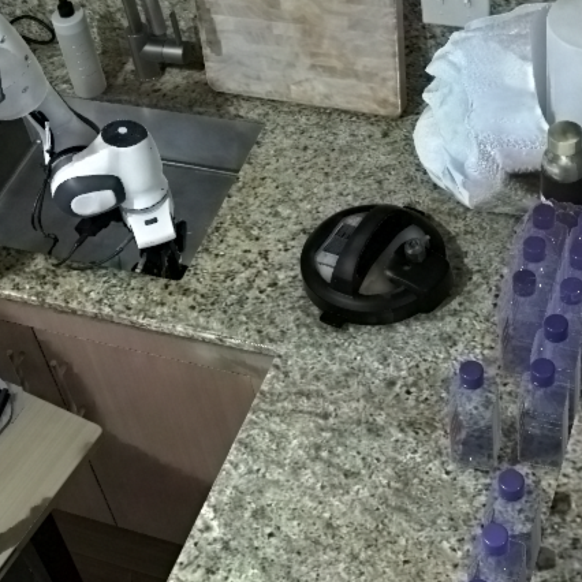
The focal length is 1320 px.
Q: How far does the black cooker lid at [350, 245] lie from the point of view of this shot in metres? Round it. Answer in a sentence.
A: The black cooker lid at [350, 245] sits 2.0 metres from the camera.
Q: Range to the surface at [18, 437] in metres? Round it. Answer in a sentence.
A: From where the picture was taken, the surface at [18, 437] is about 2.0 metres away.
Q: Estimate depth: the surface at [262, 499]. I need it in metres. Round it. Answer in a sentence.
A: From the viewpoint of this photo, the surface at [262, 499] is 1.8 metres away.
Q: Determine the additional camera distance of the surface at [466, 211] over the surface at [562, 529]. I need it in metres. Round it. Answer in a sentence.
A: The distance from the camera to the surface at [466, 211] exceeds that to the surface at [562, 529] by 0.5 metres.
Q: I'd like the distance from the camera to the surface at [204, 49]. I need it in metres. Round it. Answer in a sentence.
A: The depth at the surface at [204, 49] is 2.3 metres.
